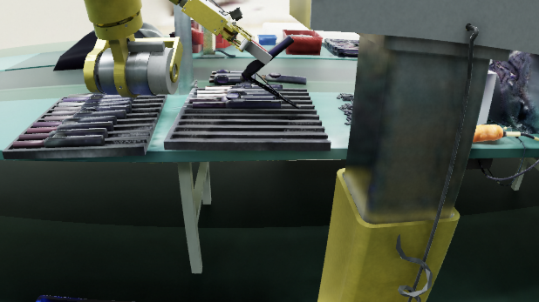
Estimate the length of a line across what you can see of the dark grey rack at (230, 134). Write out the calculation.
Actual size ≈ 33.3 cm
Edges: (175, 118), (319, 119)
Apparent size = √((319 - 175)² + (119 - 118)²) = 144 px
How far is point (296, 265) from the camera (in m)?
1.417
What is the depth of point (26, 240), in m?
1.412
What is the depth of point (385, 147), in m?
0.367
